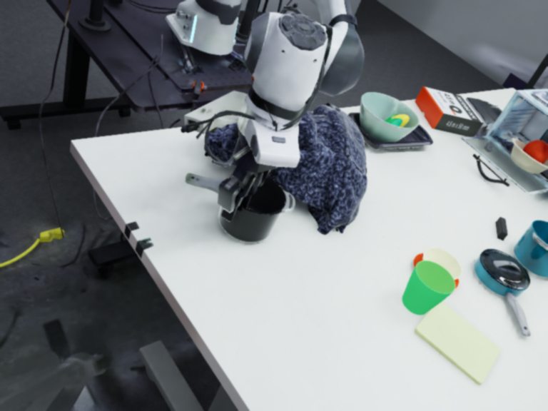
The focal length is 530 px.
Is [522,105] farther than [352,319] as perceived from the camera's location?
Yes

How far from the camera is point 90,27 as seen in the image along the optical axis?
58.10 inches

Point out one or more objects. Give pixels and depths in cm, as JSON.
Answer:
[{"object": "green cup", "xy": [422, 291], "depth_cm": 92.6}, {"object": "pale yellow rectangular slab", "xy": [460, 338], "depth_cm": 95.2}, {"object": "teal frying pan", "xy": [494, 283], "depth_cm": 108.4}]

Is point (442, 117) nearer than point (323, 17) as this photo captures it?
No

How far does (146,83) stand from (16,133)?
3.519ft

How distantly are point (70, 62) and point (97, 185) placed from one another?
136.5 centimetres

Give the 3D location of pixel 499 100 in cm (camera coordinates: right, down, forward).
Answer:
(85.7, -40.0, 201.4)

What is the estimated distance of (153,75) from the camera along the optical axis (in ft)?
4.63

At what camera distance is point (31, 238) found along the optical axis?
70.51 inches

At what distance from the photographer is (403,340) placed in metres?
0.91

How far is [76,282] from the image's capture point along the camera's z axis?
1.72 metres

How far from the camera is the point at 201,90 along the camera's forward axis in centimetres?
139.8

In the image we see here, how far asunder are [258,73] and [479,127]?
112.1cm

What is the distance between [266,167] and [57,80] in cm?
206.8

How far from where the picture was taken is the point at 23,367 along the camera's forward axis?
1455 mm

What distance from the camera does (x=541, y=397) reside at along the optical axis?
0.92m

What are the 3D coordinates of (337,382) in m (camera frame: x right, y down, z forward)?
(0.097, 0.269, 0.804)

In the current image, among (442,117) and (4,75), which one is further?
(4,75)
